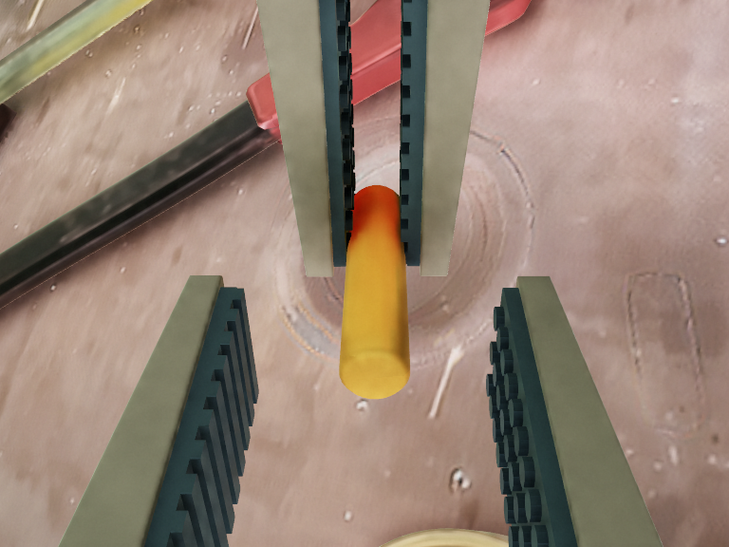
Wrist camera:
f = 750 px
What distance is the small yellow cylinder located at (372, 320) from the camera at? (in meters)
0.096 m
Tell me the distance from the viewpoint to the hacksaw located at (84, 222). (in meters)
0.330 m
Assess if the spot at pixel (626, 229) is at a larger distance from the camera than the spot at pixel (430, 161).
Yes
